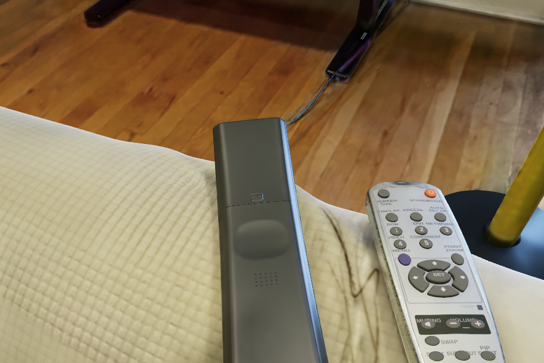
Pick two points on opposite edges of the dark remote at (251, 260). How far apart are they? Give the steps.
Actual size: about 4.6 cm
Endpoints: (220, 263), (307, 256)
Size in the image = sqrt((307 - 220)^2 + (263 - 256)^2) = 87 px
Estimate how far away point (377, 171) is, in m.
1.39
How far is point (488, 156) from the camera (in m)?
1.43
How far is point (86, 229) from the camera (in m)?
0.33
